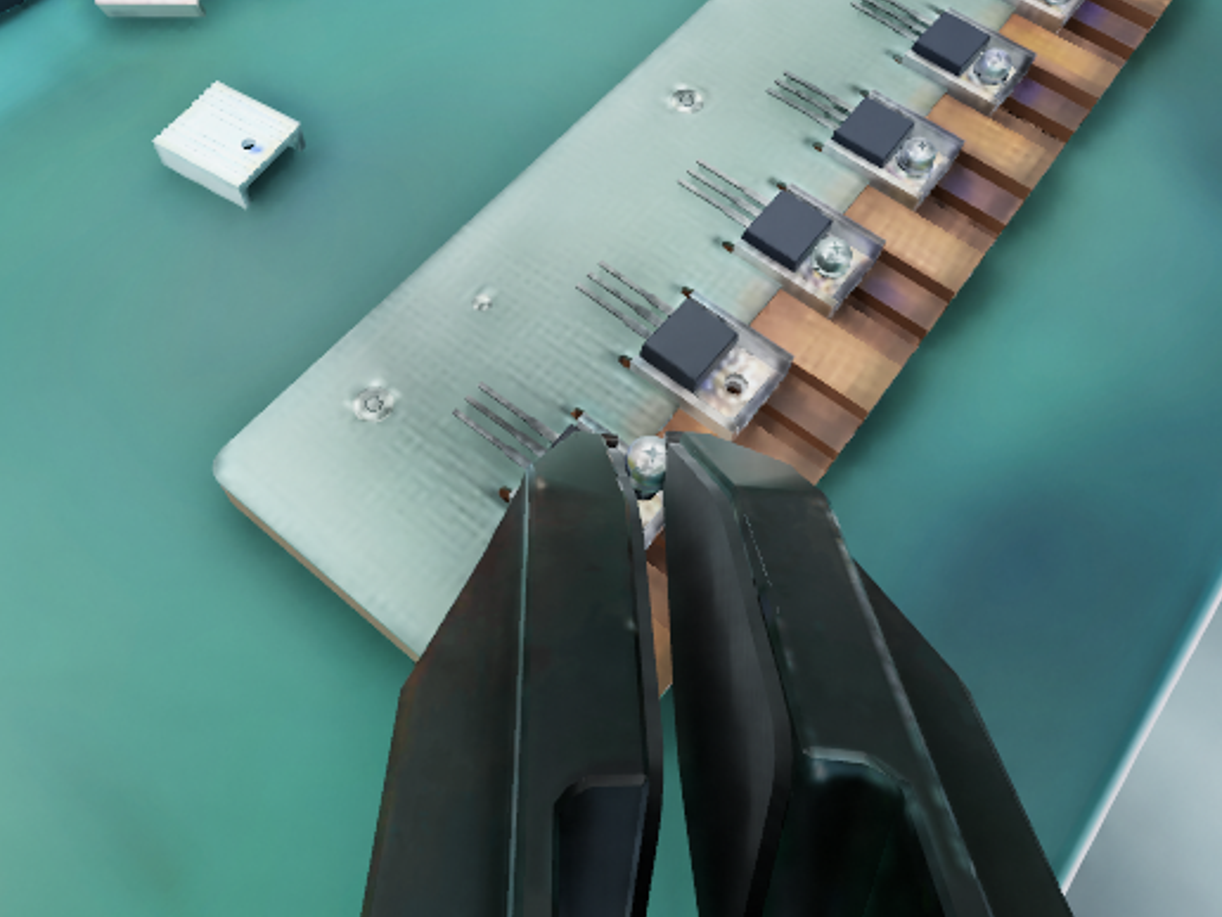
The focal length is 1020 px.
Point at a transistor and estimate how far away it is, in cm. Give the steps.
Location: (695, 361)
Endpoints: (587, 274), (757, 393)
Span in the image = √((757 − 587)² + (393 − 274)²) = 208 px
True span ≈ 2.9 cm
Depth = focal length × true span / span in the image = 1020 × 2.9 / 208 = 14.2 cm
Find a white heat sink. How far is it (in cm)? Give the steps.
Location: (214, 148)
Endpoints: (205, 186), (252, 99)
Span in the image = √((252 − 205)² + (186 − 99)²) = 99 px
True span ≈ 1.6 cm
Depth = focal length × true span / span in the image = 1020 × 1.6 / 99 = 16.5 cm
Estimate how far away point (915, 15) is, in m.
0.173
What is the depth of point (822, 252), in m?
0.145
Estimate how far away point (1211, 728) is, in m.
0.849
